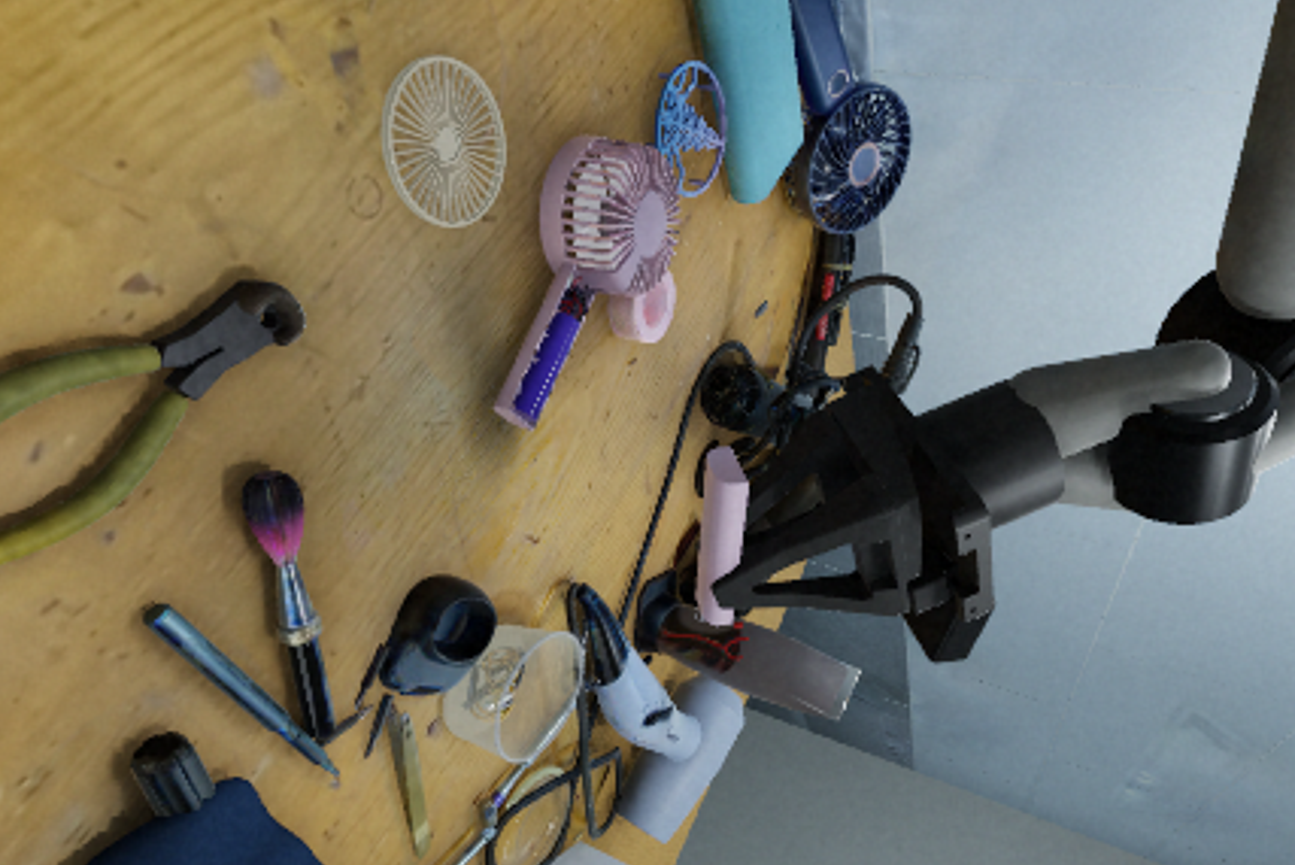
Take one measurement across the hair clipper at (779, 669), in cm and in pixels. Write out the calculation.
Physical span ≈ 13.6 cm
Edges: (661, 622), (848, 697)
Apparent span = √((848 − 661)² + (697 − 622)²) = 201 px
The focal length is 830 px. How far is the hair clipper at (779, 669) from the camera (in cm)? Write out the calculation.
Distance from the camera = focal length × physical span ÷ apparent span = 830 × 13.6 ÷ 201 = 56.2 cm
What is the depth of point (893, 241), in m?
0.776
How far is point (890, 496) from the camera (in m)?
0.302
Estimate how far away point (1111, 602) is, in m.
1.147
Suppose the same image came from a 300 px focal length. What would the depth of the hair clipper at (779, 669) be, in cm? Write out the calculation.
Distance from the camera = focal length × physical span ÷ apparent span = 300 × 13.6 ÷ 201 = 20.3 cm
